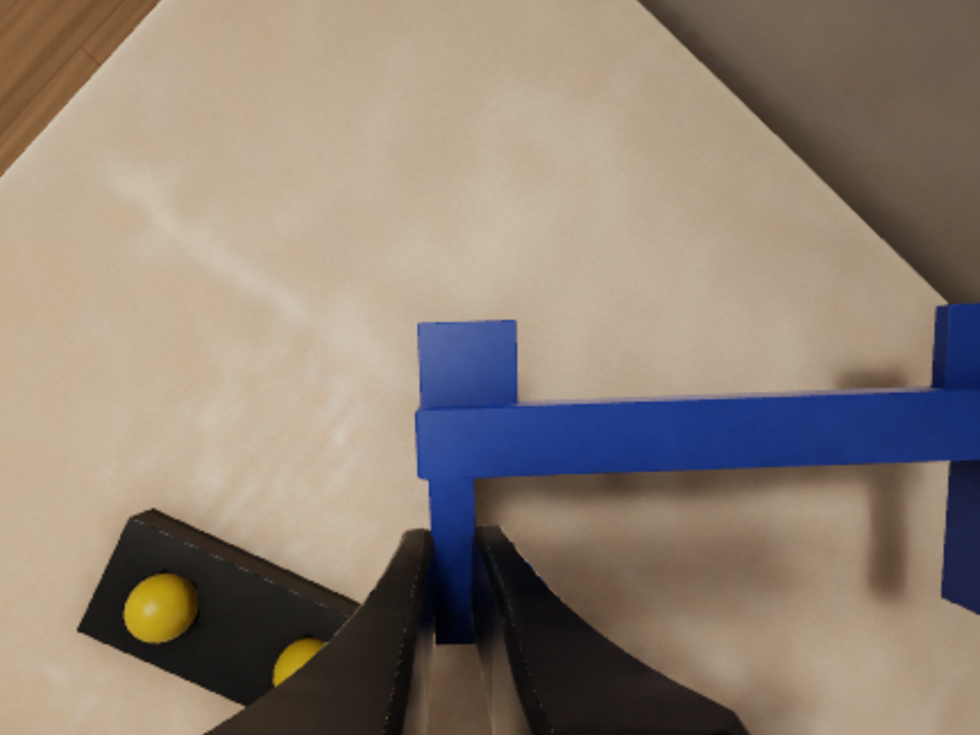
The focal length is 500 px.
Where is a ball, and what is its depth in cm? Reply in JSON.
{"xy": [146, 609], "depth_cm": 13.0}
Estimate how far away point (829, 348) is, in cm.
15.6
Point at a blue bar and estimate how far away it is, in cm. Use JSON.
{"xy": [461, 364], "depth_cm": 11.2}
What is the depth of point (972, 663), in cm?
16.0
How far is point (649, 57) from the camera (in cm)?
15.3
